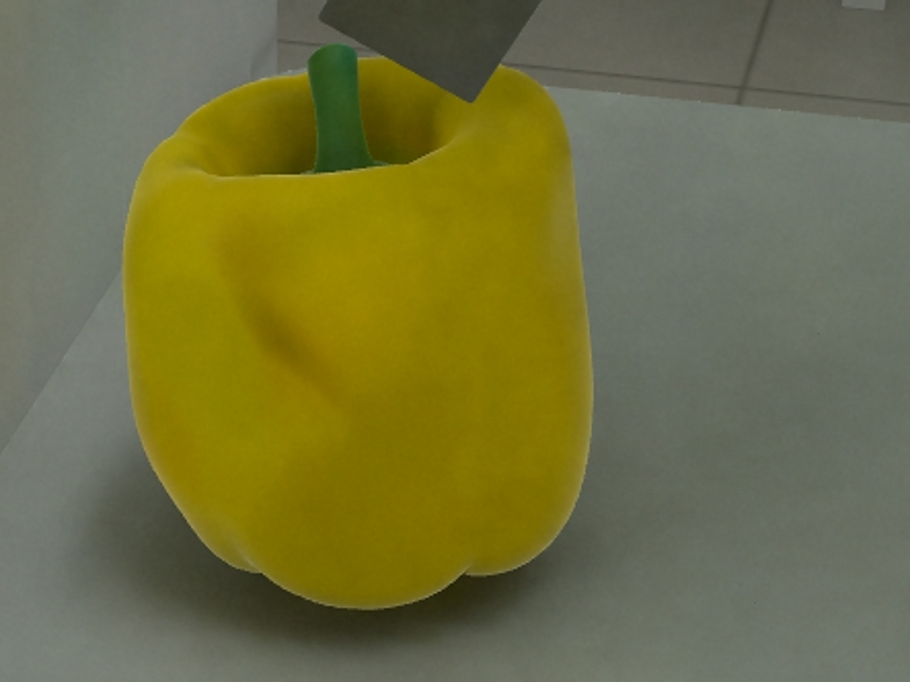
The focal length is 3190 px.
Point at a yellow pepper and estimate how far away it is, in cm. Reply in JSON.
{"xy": [286, 385], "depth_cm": 45.7}
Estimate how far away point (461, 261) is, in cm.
45.2
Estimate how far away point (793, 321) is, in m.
0.580
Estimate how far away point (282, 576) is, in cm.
48.0
